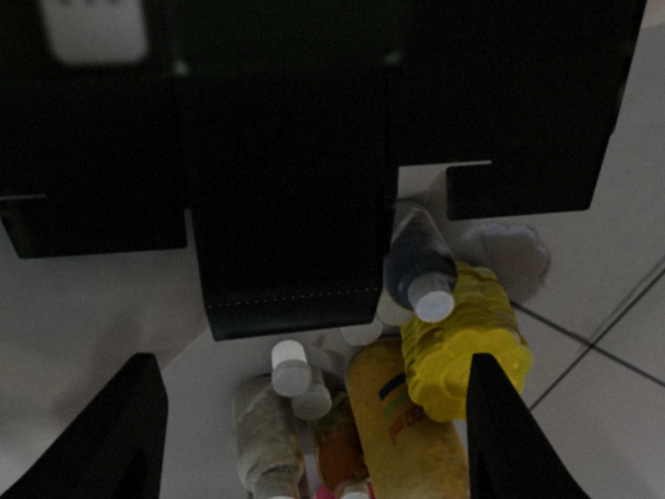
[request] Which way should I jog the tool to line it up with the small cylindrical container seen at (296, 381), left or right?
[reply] Left for the small cylindrical container seen at (296, 381).
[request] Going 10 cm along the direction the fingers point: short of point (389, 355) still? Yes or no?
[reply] Yes
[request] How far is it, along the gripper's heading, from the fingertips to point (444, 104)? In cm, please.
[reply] I'd say 3 cm.
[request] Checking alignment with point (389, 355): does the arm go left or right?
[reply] Should be right.
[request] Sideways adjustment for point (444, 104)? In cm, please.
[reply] It's 2 cm to the right.
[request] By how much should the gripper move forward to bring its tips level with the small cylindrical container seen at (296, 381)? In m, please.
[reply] Around 0.26 m forward.
